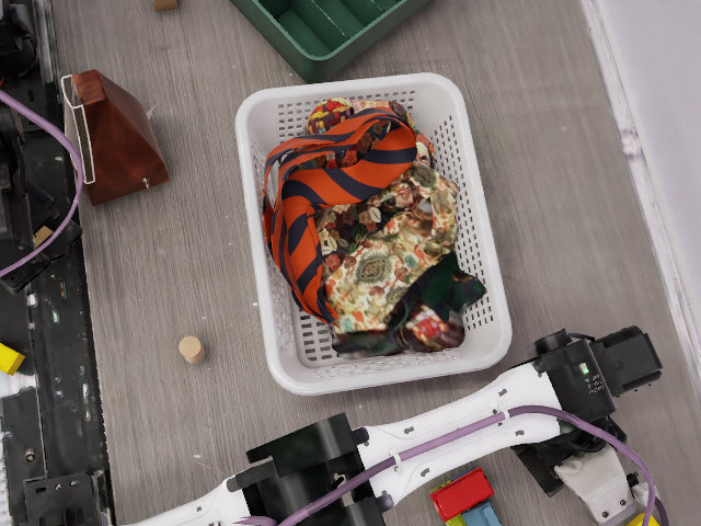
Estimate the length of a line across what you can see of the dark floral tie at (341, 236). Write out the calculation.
Physical size: about 4.9 cm
Opposite edges: (324, 219), (354, 249)
Apparent size = sqrt((354 - 324)^2 + (249 - 219)^2) = 42 px
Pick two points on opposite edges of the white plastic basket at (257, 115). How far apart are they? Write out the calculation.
Physical size: about 35.0 cm
Opposite edges: (351, 80), (394, 383)
Apparent size = sqrt((394 - 351)^2 + (383 - 80)^2) = 306 px
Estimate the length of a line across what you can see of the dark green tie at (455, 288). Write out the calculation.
Physical size: about 6.9 cm
Opposite edges: (427, 266), (475, 303)
Apparent size = sqrt((475 - 427)^2 + (303 - 266)^2) = 61 px
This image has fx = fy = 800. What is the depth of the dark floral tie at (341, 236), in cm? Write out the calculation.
Depth = focal length * physical size / apparent size = 800 * 4.9 / 42 = 93.3 cm
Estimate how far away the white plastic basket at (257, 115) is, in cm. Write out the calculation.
Depth = focal length * physical size / apparent size = 800 * 35.0 / 306 = 91.5 cm
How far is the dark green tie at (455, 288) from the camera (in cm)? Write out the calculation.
Depth = focal length * physical size / apparent size = 800 * 6.9 / 61 = 90.5 cm
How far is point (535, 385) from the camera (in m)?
0.658
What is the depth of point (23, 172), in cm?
71.5
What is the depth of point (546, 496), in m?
0.929
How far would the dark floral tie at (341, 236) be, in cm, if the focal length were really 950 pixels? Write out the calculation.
Depth = focal length * physical size / apparent size = 950 * 4.9 / 42 = 110.8 cm
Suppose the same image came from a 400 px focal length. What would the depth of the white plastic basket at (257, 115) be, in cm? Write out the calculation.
Depth = focal length * physical size / apparent size = 400 * 35.0 / 306 = 45.8 cm
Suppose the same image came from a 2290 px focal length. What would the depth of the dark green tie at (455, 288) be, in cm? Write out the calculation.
Depth = focal length * physical size / apparent size = 2290 * 6.9 / 61 = 259.0 cm
